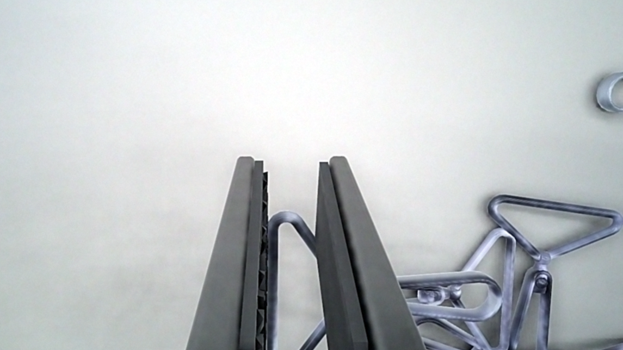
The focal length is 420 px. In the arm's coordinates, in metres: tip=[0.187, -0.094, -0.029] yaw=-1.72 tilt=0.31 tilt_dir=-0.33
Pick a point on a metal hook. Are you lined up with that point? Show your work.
Metal hook: at (501, 347)
Going straight down, the gripper lands at: (279, 166)
Error right in the picture ≈ 0.080 m
Error up in the picture ≈ -0.068 m
Picture right, in the arm's axes = (cos(yaw), sin(yaw)) = (cos(-1.72), sin(-1.72)) = (-0.149, -0.989)
Picture up, in the arm's axes = (-sin(yaw), cos(yaw)) = (0.989, -0.149)
Move = error right · picture right + error up · picture up = 0.080 · (-0.149, -0.989) + (-0.068) · (0.989, -0.149) = (-0.079, -0.069) m
New position = tip + move = (0.187, -0.094) + (-0.079, -0.069) = (0.108, -0.163) m
Length of the move = √((-0.079)² + (-0.069)²) = 0.105 m
Lined up (within 0.02 m)? 0.105 ≥ 0.02, so no
